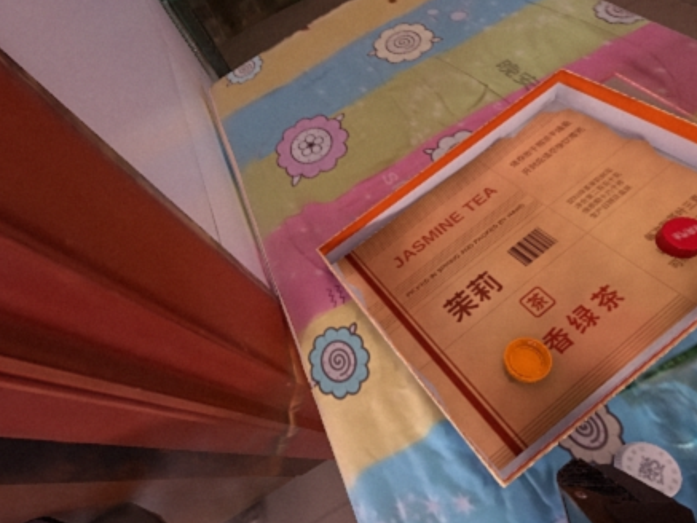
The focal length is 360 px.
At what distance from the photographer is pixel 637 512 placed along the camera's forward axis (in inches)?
5.14

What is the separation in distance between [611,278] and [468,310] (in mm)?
111

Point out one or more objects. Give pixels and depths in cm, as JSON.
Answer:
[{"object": "cardboard tray", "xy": [544, 179], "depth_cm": 33.1}, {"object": "light orange bottle cap", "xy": [528, 369], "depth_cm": 25.4}, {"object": "red bottle cap", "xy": [689, 232], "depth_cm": 25.8}]

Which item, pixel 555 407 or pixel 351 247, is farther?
pixel 351 247

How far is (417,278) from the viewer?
1.050 feet

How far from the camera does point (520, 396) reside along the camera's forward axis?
0.816 ft

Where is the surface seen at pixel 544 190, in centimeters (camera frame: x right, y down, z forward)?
(18.2, -6.5, 32.6)

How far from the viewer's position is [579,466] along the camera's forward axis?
0.595ft

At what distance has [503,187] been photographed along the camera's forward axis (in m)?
0.341

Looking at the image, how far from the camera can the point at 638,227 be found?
0.284 meters

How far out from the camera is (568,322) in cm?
26.4

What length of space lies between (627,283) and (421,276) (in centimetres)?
15.7

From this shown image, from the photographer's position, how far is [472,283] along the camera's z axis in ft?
0.991

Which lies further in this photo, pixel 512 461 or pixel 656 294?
pixel 656 294

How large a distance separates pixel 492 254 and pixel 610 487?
19.1cm

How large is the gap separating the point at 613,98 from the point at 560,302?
0.204m

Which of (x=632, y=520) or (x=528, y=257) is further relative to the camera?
(x=528, y=257)

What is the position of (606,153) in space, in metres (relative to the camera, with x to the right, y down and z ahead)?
(0.240, -0.099, 0.327)
